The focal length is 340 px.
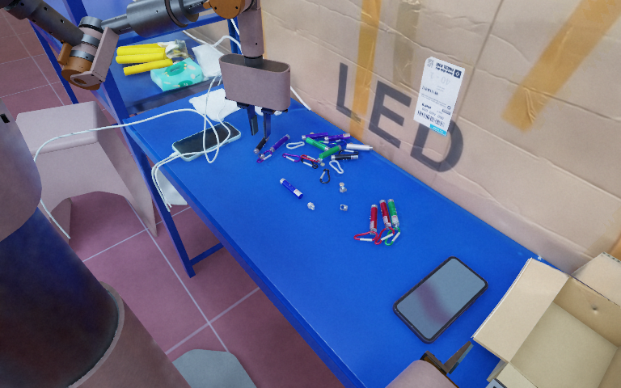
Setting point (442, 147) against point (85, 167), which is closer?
point (442, 147)

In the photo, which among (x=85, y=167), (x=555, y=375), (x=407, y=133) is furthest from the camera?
(x=85, y=167)

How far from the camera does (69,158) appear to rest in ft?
4.016

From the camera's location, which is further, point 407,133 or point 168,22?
point 407,133

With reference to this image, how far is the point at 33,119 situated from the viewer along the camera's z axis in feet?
4.199

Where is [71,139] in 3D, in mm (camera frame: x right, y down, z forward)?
(-850, -194, 1201)

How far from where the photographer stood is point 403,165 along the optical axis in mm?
754

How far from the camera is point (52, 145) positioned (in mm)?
1178

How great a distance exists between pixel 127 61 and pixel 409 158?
906mm

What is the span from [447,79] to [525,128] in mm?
148

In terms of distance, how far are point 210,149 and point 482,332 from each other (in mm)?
633

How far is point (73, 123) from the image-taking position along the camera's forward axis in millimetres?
1270

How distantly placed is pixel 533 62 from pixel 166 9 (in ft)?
1.878

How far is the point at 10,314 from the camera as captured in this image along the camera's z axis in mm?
322

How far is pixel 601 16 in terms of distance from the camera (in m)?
0.392

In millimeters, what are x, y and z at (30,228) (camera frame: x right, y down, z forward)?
(-273, 33, 329)

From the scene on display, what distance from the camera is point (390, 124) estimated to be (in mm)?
731

